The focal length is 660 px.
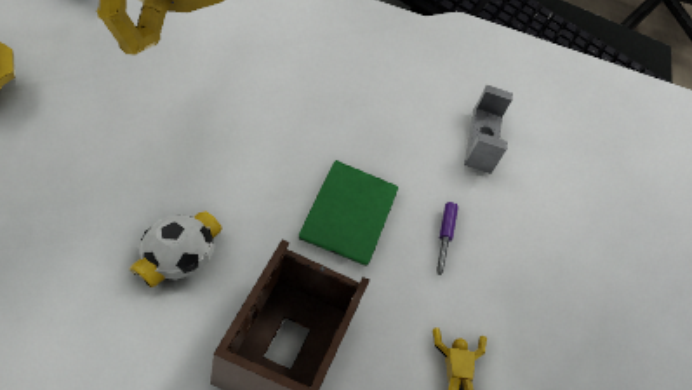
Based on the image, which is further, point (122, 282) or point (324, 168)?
point (324, 168)

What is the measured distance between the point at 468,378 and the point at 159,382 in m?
0.183

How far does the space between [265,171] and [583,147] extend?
28.3cm

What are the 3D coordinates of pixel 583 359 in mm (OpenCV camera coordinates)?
(170, 118, 452)

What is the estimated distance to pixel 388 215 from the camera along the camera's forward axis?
19.22 inches

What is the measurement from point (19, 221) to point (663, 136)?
0.532m

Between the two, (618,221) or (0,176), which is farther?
(618,221)

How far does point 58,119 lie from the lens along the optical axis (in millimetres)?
481

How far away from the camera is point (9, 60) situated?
0.471 metres

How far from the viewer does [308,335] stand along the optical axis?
42.1 cm

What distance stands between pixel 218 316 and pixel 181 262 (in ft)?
0.132

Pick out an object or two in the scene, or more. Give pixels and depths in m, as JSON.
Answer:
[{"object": "brown box", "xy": [308, 286], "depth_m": 0.426}, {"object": "grey u-shaped block", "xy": [482, 119], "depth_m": 0.543}, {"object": "soccer ball", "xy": [164, 249], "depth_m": 0.417}, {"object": "panel", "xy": [359, 215], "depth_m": 0.477}]

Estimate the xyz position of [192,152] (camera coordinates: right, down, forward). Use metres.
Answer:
(-0.105, -0.031, 0.486)

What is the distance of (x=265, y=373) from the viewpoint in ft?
1.180

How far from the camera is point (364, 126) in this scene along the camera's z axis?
1.738 feet

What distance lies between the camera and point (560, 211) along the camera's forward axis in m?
0.521

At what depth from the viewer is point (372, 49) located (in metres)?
0.579

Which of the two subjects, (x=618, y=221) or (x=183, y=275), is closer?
(x=183, y=275)
